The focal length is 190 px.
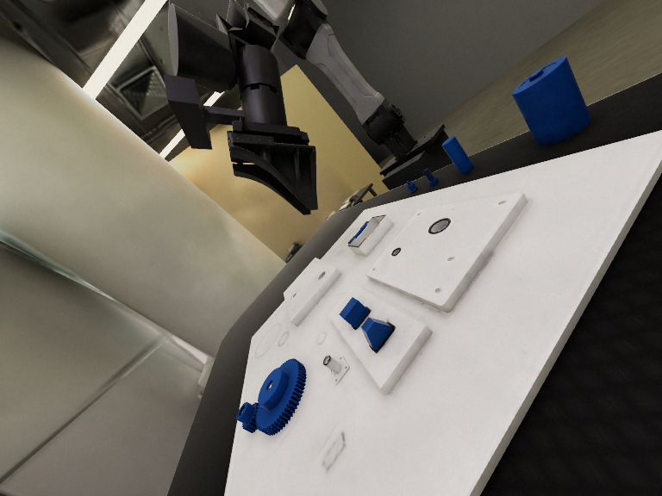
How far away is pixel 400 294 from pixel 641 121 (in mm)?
204

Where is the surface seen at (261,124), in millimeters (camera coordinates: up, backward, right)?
(145, -227, -81)

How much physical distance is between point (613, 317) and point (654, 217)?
60mm

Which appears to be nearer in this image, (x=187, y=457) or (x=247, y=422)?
(x=247, y=422)

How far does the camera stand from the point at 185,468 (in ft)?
0.818

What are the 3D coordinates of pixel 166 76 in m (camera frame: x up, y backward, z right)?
(0.165, -0.186, -0.158)

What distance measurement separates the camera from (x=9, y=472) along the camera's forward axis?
616 millimetres

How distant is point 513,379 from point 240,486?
8.55 inches

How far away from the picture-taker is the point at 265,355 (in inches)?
11.73

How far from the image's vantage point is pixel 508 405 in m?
0.083

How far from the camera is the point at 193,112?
0.672ft

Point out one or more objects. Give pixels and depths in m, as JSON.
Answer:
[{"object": "large blue cylinder", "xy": [546, 113], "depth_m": 0.166}, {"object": "small blue block", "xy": [373, 332], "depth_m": 0.139}, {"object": "large blue gear", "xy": [272, 413], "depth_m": 0.174}, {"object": "small blue toothed cylinder", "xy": [248, 411], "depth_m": 0.193}, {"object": "blue peg", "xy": [465, 167], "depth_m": 0.250}]

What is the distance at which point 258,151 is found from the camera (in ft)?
0.773

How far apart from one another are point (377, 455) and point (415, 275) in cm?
11.9

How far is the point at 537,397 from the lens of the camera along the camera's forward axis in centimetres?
8.3

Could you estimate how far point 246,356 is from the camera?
1.243 feet

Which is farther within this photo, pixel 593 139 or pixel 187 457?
pixel 187 457

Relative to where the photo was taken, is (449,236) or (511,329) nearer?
(511,329)
